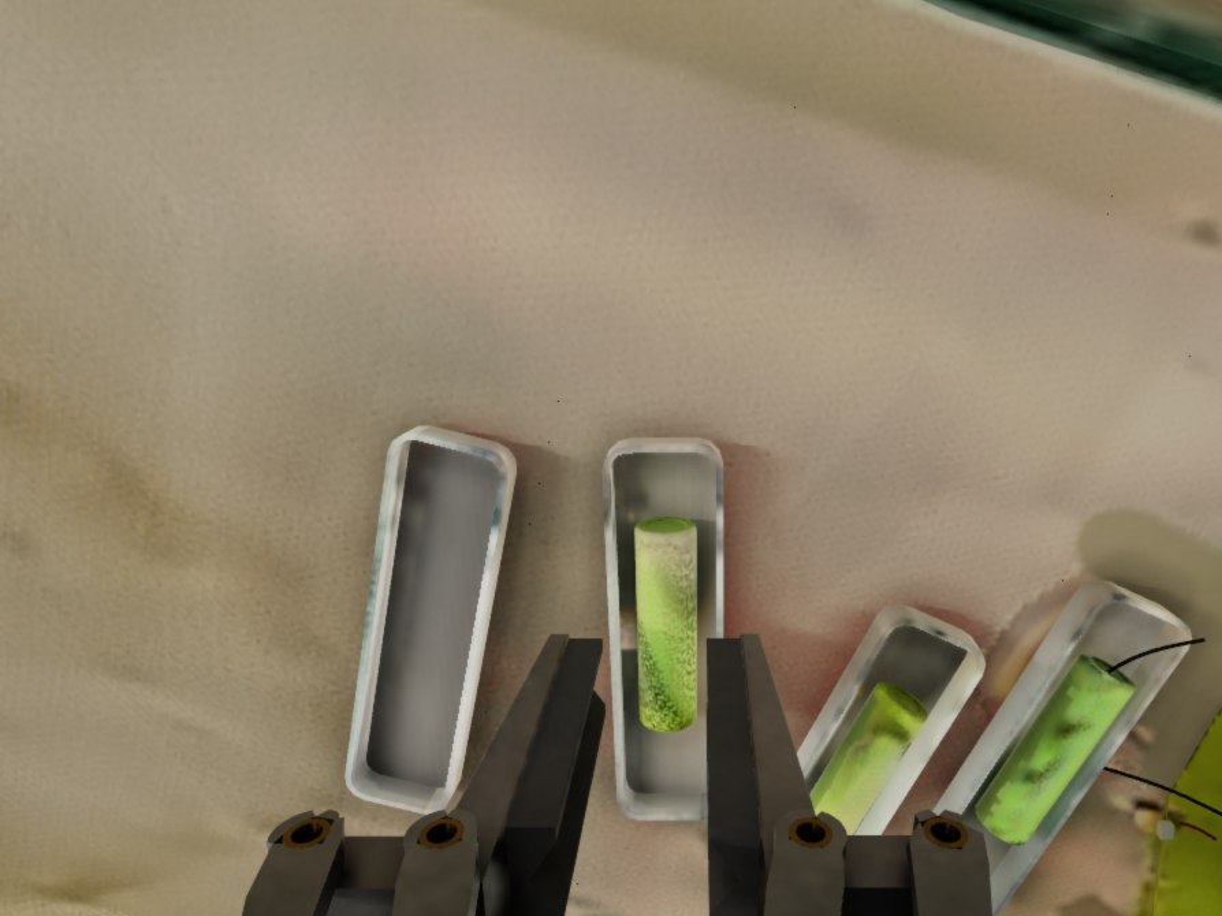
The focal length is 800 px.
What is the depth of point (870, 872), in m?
0.108
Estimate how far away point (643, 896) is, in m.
0.237
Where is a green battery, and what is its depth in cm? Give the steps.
Position in the image: (677, 607)
Opposite edges: (665, 516), (665, 732)
Size in pixels = 732 - 516 = 216 px
Actual size: about 5.4 cm
Depth = focal length * actual size / size in pixels = 800 * 5.4 / 216 = 20.0 cm
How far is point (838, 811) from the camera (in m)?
0.205
